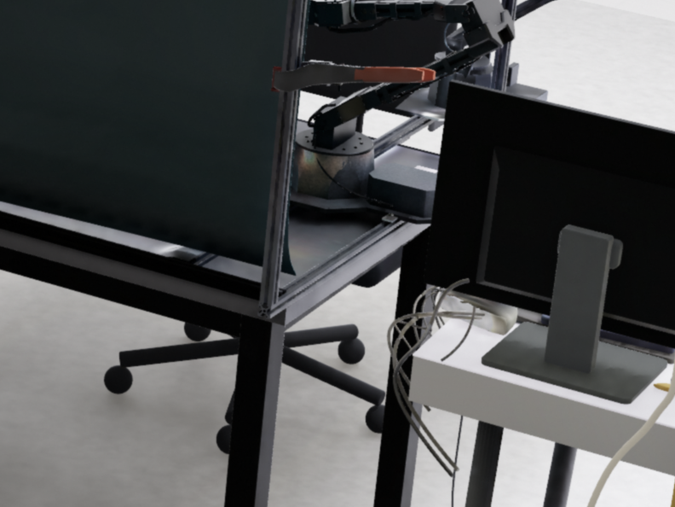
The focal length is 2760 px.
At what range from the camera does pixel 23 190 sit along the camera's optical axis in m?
4.130

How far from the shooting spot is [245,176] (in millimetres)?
3930

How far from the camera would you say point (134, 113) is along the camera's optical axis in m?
3.980

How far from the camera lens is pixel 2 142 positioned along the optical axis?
409.7cm

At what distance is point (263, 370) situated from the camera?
4.045 meters

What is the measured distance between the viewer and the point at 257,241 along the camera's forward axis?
3.972m

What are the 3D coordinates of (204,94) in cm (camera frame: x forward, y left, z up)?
(391.9, 18.8, 22.5)

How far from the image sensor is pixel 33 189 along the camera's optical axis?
4.118 metres

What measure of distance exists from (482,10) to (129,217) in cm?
61.0

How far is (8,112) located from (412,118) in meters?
0.898

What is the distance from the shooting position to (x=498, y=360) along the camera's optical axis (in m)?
3.882

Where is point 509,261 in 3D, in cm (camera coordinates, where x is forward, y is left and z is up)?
(390.7, -24.3, -1.1)

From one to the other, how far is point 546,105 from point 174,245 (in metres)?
0.637

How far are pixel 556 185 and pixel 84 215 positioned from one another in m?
0.731

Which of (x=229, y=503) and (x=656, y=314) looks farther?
(x=229, y=503)

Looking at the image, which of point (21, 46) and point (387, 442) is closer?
point (21, 46)
